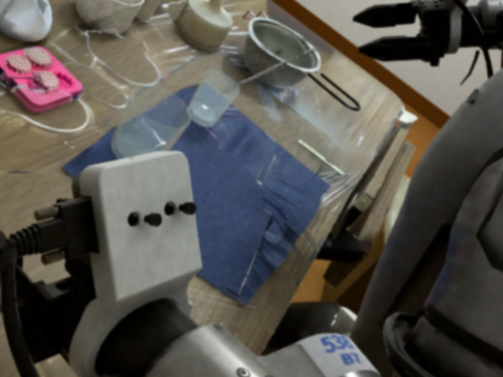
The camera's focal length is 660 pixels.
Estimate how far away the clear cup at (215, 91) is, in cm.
88.0
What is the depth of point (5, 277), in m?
0.244
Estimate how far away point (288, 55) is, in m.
1.115
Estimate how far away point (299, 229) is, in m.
0.813
